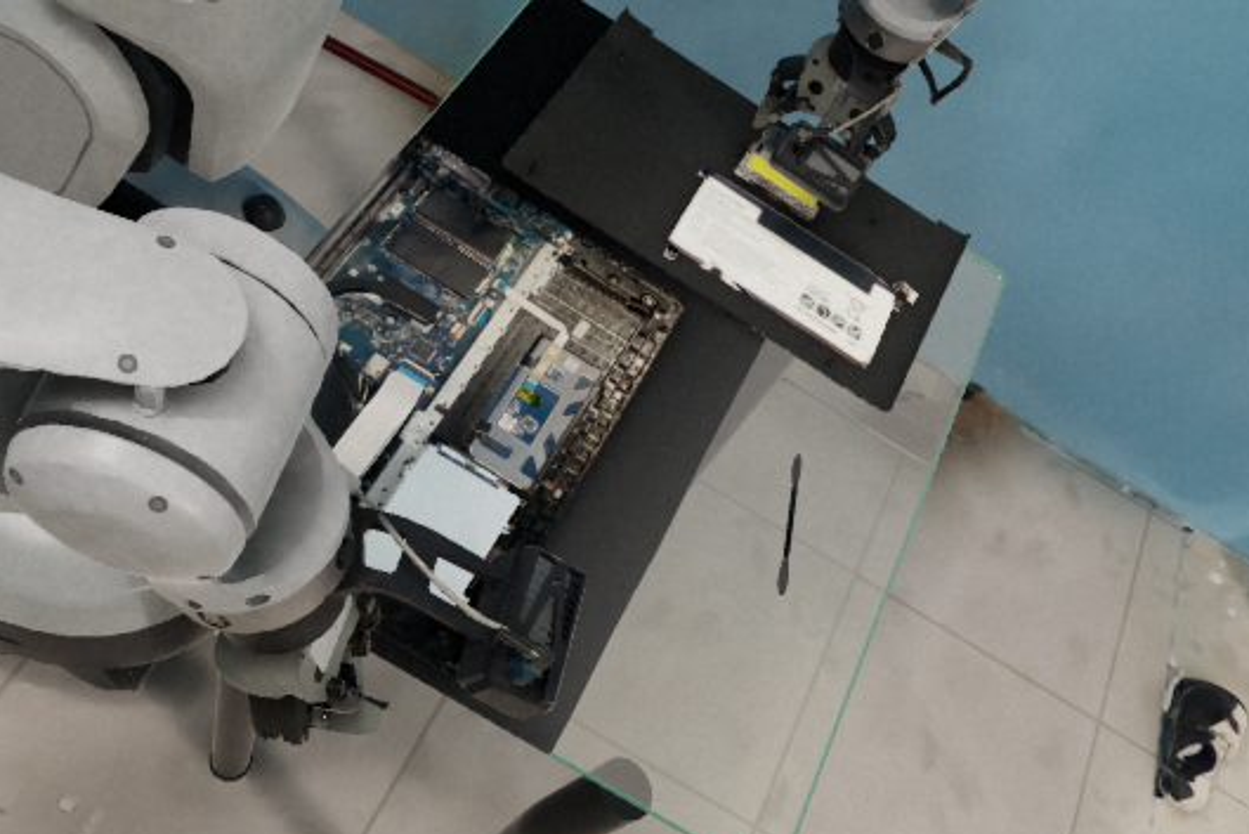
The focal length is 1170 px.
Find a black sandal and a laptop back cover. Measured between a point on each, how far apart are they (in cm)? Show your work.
Black sandal: at (1186, 780), depth ≈ 182.2 cm
Laptop back cover: at (596, 142), depth ≈ 96.7 cm
Difference across the image ≈ 115.2 cm
Depth difference = 182.2 - 96.7 = 85.5 cm
Total distance = sqrt(difference across the image^2 + depth difference^2) = sqrt(115.2^2 + 85.5^2) = 143.5 cm
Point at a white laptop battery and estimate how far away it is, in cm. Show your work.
Pixel: (841, 289)
Edges: (684, 210), (884, 325)
Span in pixels = sqrt((884 - 684)^2 + (325 - 210)^2) = 231 px
Actual span ≈ 19.2 cm
Depth = focal length * actual span / span in pixels = 1170 * 19.2 / 231 = 97.2 cm
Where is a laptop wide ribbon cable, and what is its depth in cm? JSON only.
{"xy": [357, 435], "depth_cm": 77.2}
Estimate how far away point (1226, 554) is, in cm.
207.6
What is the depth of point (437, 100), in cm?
192.1
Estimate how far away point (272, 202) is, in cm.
128.7
